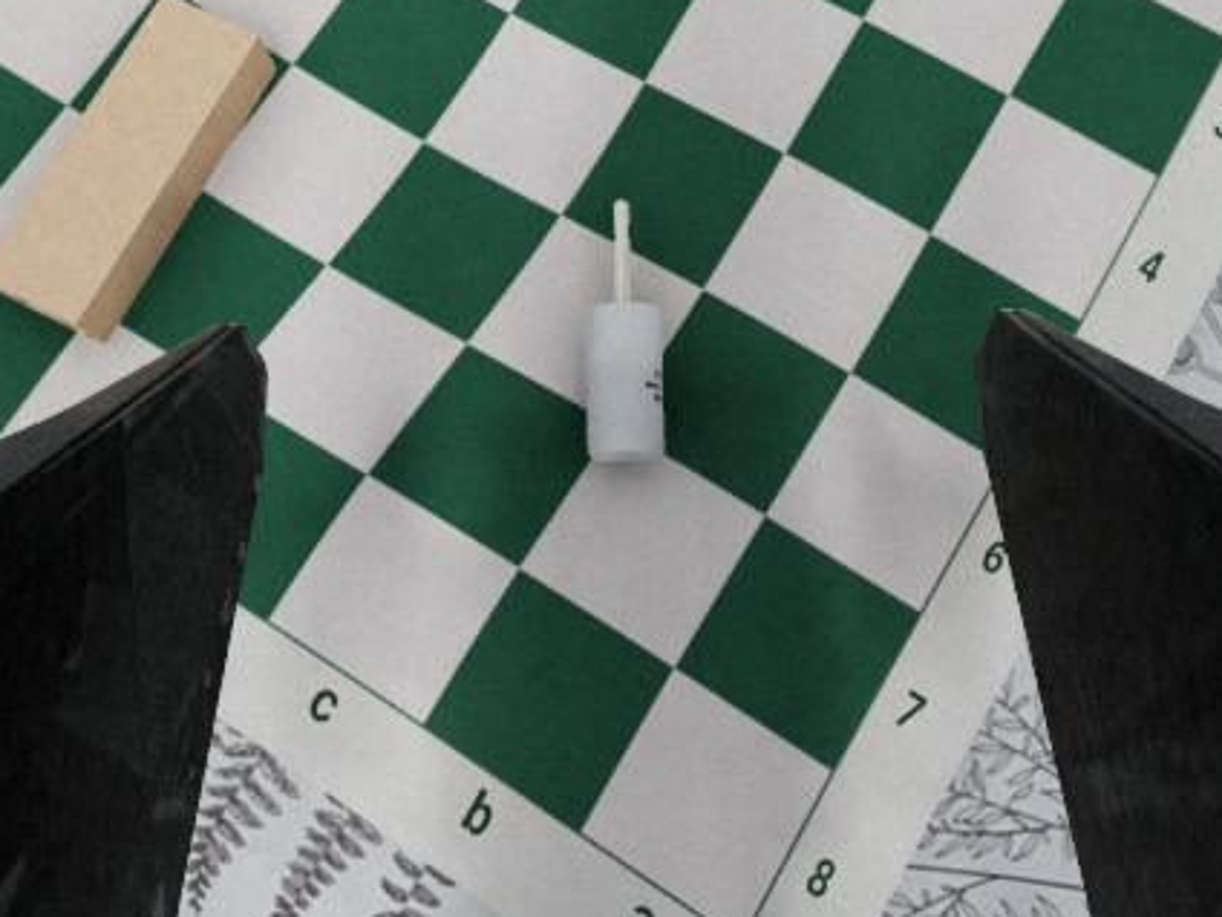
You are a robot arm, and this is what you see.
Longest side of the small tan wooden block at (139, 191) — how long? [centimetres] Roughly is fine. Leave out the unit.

7

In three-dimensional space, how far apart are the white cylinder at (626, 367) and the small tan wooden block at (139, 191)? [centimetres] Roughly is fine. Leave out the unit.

11

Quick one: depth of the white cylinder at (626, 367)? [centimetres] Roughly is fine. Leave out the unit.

24

